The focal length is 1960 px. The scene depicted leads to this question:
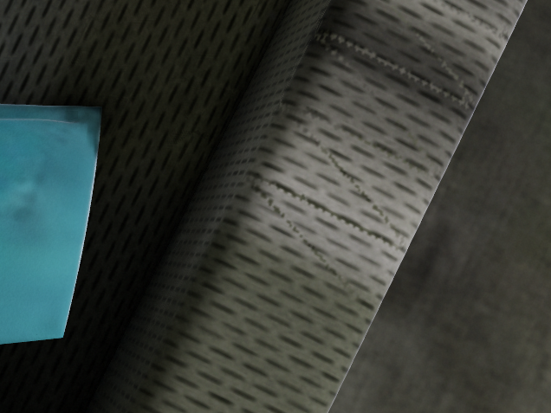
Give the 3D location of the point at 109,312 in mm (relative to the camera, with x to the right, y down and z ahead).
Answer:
(-129, 83, 1520)

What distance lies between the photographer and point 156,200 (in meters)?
1.525

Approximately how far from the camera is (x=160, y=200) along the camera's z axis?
1527 millimetres

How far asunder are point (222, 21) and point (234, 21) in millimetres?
10

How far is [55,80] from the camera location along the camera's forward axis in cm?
149.1

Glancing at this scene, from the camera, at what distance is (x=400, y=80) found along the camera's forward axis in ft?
4.489

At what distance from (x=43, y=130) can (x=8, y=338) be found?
8.17 inches

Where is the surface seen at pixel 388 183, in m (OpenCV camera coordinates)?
(0.078, -0.016, 1.365)

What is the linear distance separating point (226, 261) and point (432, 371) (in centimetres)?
69.1

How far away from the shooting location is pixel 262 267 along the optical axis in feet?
4.424

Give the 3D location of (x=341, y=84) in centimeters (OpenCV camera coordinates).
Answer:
(4.6, -8.5, 136.1)

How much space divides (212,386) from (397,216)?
17.5 centimetres

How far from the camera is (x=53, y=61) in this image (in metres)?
1.491

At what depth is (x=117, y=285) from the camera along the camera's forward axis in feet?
4.984

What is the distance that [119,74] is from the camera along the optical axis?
4.938 ft

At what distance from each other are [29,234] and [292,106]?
0.203 meters

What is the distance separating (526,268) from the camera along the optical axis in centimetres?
201.9
